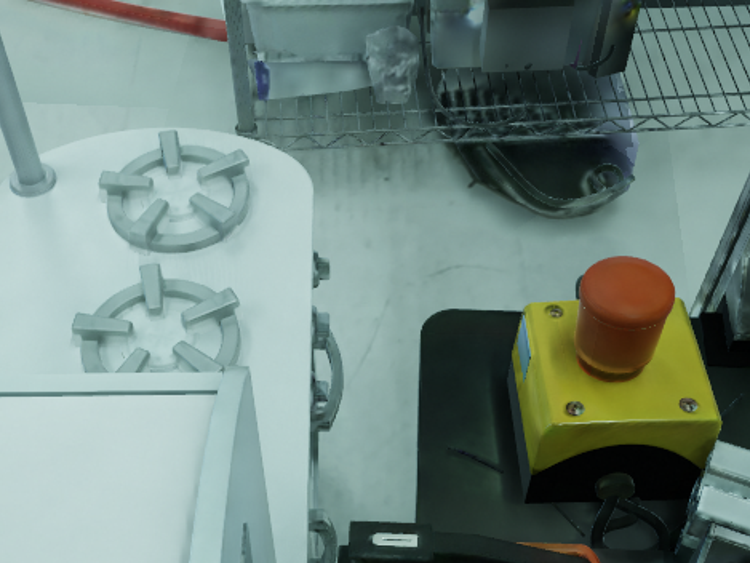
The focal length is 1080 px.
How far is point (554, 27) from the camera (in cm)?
142.5
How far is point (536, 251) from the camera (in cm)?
153.8
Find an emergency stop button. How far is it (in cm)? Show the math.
Pixel: (642, 376)
Endpoints: (510, 397), (705, 369)
Apparent size = sqrt((705 - 510)^2 + (397 - 369)^2) = 197 px
Actual size: about 9.0 cm
Distance from the camera = focal length * actual size / apparent size = 1080 * 9.0 / 197 = 49.3 cm
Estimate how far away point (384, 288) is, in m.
1.509
